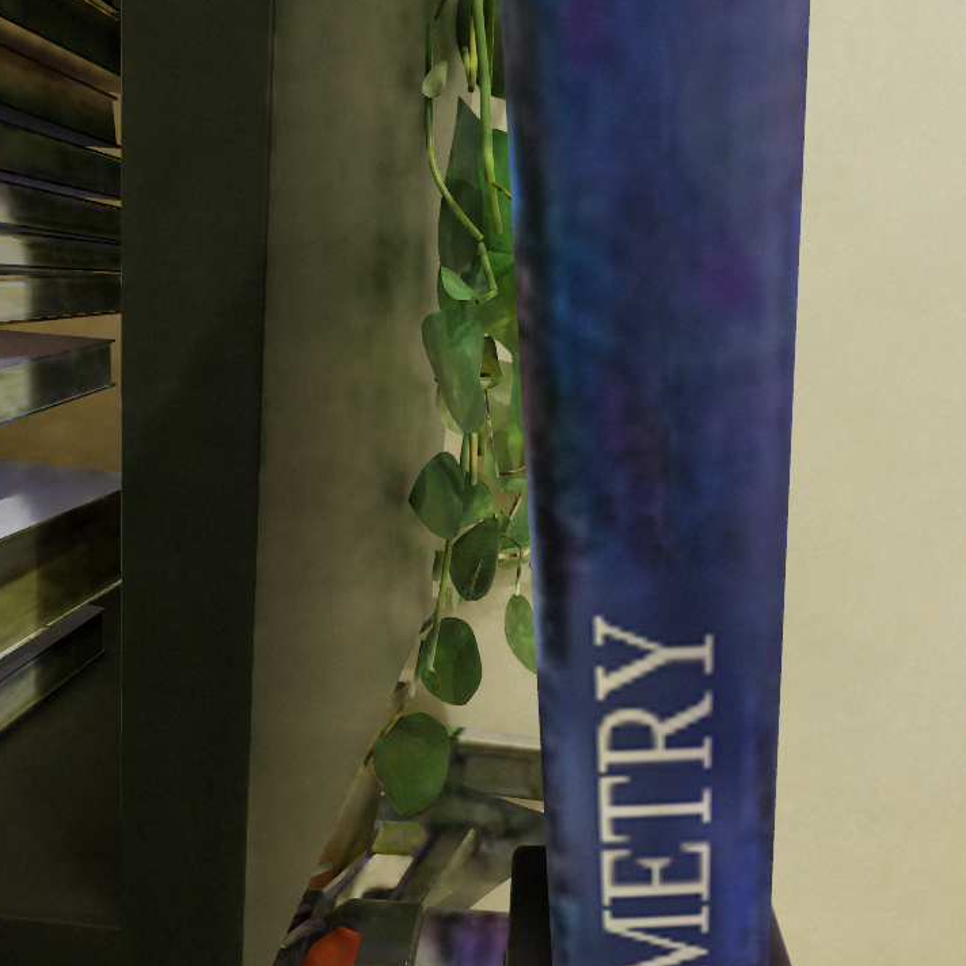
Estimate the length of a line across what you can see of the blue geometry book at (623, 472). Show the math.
Physical size ≈ 2.8 cm
Edges: (525, 472), (789, 472)
Size in pixels = 789 − 525 = 264 px
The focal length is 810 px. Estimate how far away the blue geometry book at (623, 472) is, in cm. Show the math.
Depth = focal length × physical size / size in pixels = 810 × 2.8 / 264 = 8.6 cm
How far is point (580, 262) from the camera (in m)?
0.078
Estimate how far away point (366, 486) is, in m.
0.358
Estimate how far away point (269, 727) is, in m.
0.254
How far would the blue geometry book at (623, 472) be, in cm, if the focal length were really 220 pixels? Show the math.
Depth = focal length × physical size / size in pixels = 220 × 2.8 / 264 = 2.3 cm
